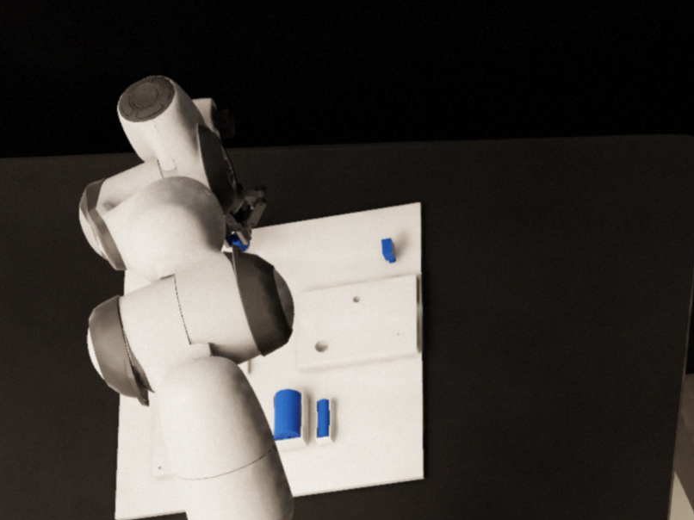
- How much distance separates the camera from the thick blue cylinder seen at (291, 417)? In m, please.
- About 4.34 m
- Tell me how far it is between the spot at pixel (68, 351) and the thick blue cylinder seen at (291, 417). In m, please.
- About 0.35 m
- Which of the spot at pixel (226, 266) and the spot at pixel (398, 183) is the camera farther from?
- The spot at pixel (398, 183)
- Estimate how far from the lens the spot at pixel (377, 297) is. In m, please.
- About 4.41 m
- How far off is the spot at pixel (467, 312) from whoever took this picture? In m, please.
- About 4.38 m
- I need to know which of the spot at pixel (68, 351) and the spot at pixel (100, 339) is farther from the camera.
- The spot at pixel (68, 351)
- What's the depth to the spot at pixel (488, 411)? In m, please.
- About 4.30 m
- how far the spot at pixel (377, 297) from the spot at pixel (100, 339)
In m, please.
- About 0.68 m
